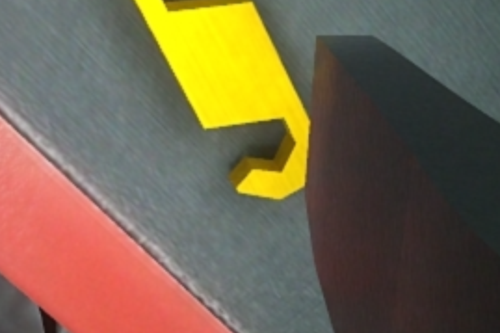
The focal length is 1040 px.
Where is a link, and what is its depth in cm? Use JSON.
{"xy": [235, 75], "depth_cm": 24.7}
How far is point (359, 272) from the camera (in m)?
0.095
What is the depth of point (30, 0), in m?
0.239
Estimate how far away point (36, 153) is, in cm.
25.6
